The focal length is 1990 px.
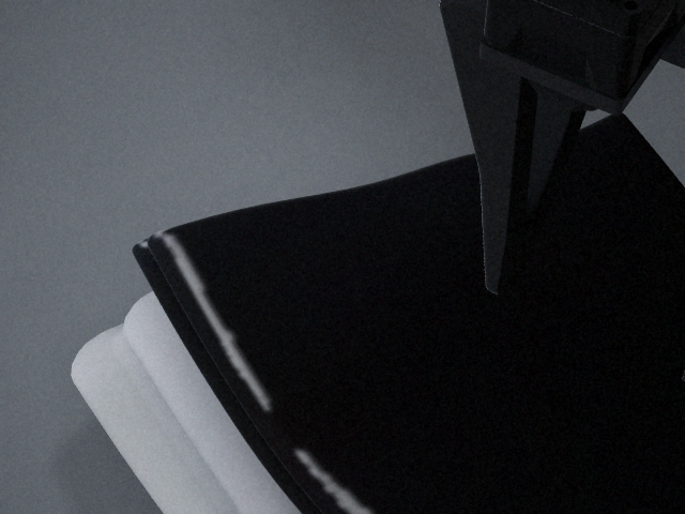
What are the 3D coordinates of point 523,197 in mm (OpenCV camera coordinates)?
(38, -13, 421)

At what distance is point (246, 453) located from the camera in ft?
1.60

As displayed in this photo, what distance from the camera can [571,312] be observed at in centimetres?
50.5

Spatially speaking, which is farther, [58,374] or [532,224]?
[58,374]

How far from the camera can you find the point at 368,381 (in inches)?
18.66

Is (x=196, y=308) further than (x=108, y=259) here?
No

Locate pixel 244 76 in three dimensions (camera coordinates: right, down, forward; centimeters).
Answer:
(-3.4, -6.3, 69.3)

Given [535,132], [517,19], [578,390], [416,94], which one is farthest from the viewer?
[416,94]

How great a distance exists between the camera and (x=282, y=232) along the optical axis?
51.2 cm

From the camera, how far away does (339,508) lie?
1.463 feet

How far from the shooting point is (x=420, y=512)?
44.8cm

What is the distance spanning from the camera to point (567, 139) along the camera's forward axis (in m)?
0.44

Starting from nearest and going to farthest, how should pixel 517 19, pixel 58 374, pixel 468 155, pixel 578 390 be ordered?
pixel 517 19 < pixel 578 390 < pixel 468 155 < pixel 58 374

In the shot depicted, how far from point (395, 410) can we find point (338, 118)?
22.9cm

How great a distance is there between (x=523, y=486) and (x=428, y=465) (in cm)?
2.2

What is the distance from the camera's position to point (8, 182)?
0.64 m

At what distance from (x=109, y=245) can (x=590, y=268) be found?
175mm

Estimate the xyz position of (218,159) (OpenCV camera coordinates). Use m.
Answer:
(-0.041, -0.032, 0.661)

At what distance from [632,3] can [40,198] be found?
37.1 cm

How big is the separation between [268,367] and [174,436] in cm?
4.7

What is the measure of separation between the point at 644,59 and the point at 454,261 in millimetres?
201

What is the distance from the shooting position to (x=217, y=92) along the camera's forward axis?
2.250 ft
